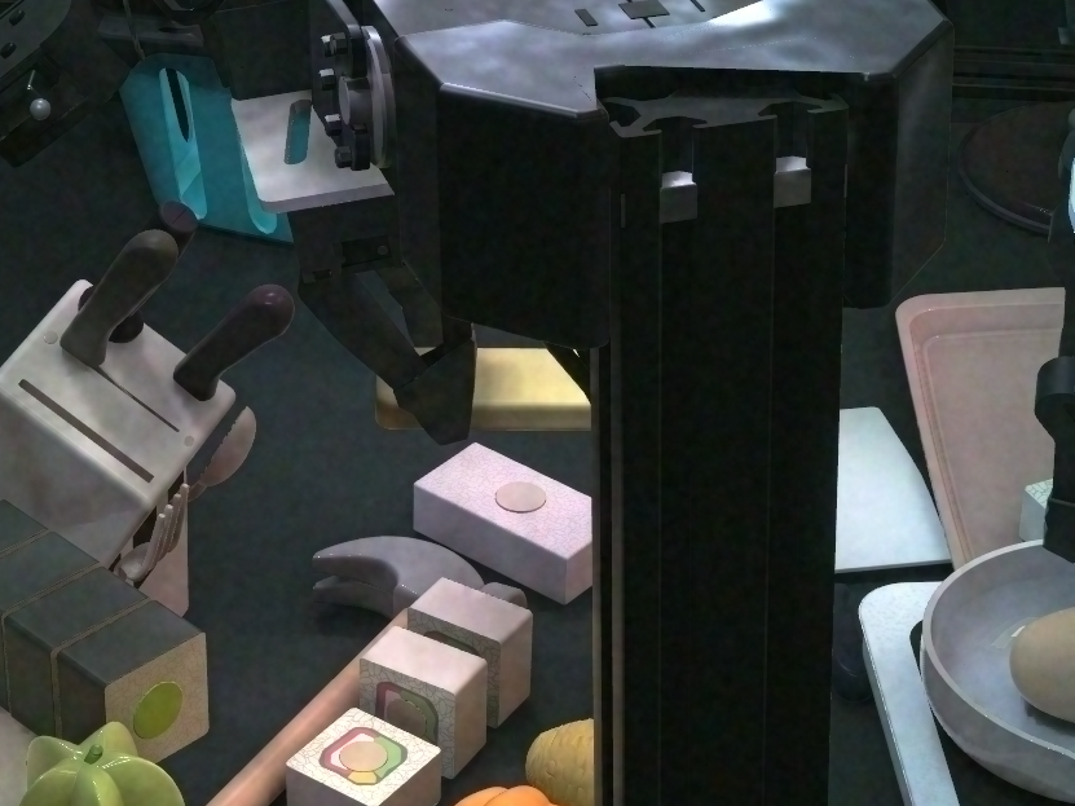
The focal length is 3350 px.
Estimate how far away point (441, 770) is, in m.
1.12
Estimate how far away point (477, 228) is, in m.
0.56
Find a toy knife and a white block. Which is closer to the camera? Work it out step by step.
Toy knife: pixel (261, 324), depth: about 108.1 cm
White block: pixel (484, 494), depth: about 121.6 cm
Comparison: 108.1 < 121.6
Closer to the camera: toy knife
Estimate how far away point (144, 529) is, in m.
1.14
